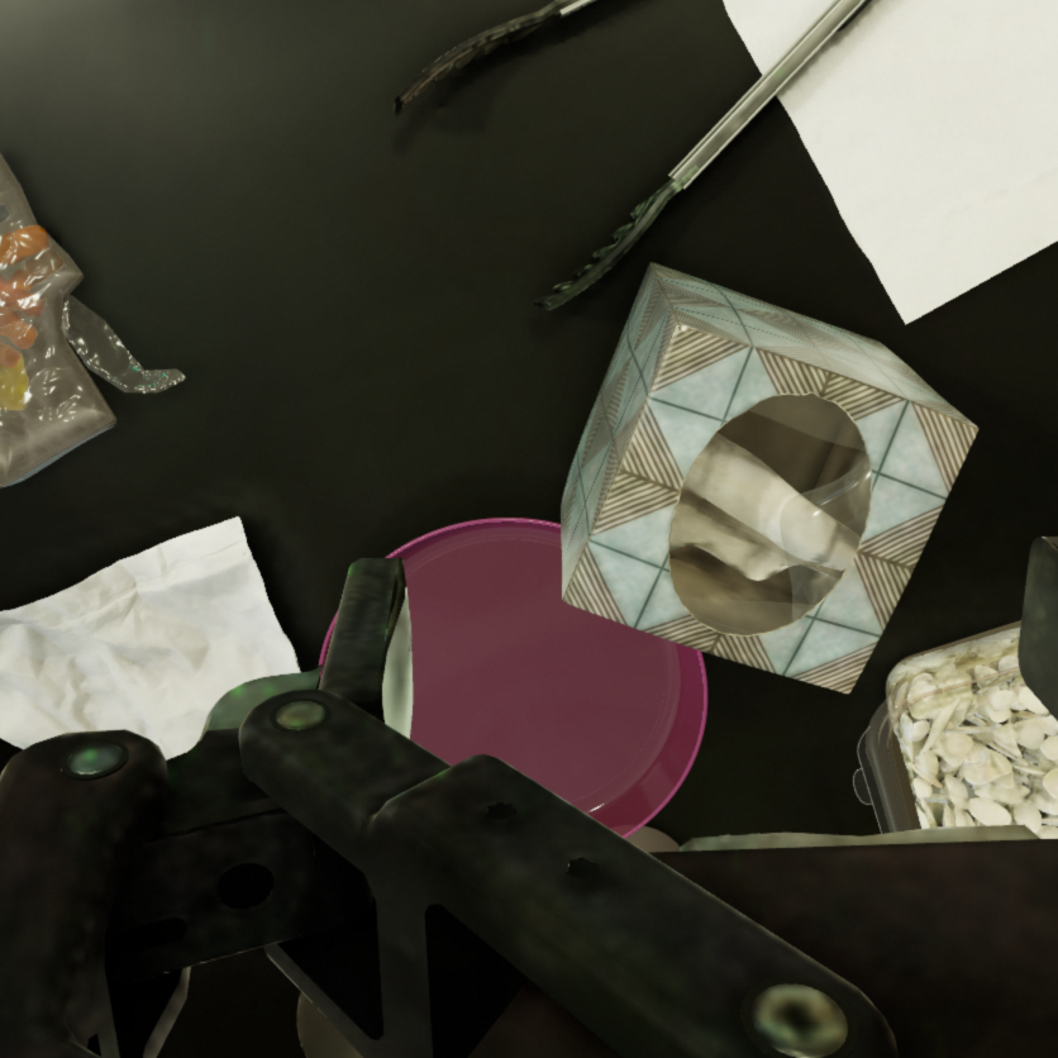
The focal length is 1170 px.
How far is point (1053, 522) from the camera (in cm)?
54.5
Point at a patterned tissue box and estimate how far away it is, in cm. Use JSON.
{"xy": [720, 368], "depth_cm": 39.6}
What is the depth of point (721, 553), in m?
0.464
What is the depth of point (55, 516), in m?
0.565
